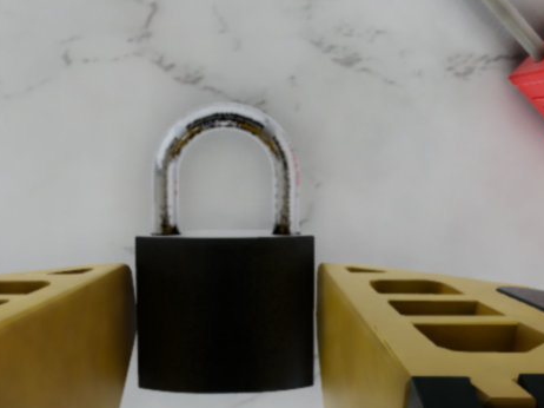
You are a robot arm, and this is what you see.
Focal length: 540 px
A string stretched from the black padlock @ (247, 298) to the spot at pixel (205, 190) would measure 0.055 meters.
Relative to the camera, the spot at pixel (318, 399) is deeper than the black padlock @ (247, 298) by 0.059 meters.
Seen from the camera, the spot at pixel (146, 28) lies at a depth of 0.137 meters.
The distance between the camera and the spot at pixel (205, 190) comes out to 0.143 meters.
